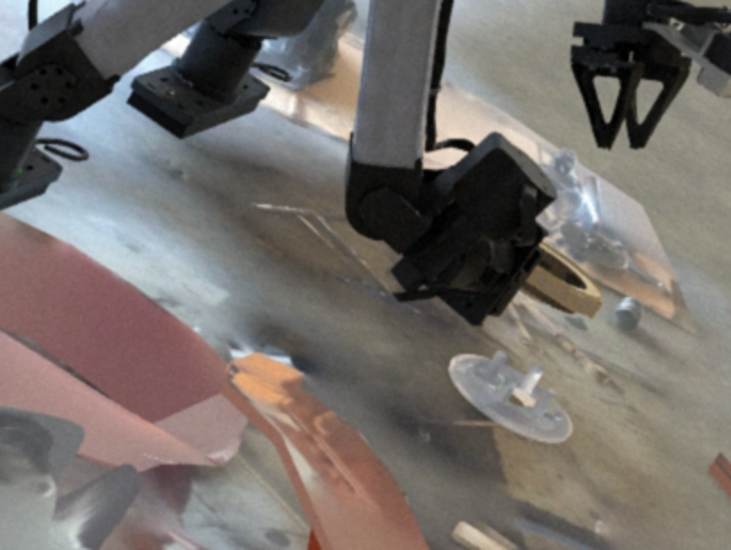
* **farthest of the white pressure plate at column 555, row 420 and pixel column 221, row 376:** The white pressure plate at column 555, row 420
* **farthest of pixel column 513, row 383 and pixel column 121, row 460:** Pixel column 513, row 383
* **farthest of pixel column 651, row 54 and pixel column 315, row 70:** Pixel column 315, row 70
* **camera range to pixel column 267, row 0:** 2.55 metres
